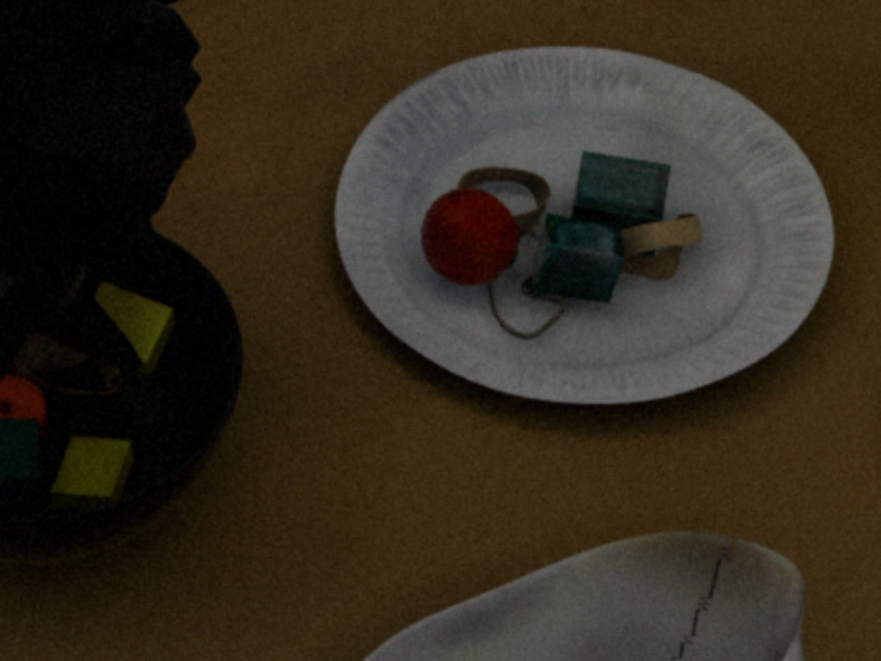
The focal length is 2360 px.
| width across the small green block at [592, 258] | 1.7 inches. |
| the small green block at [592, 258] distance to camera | 40.7 inches. |
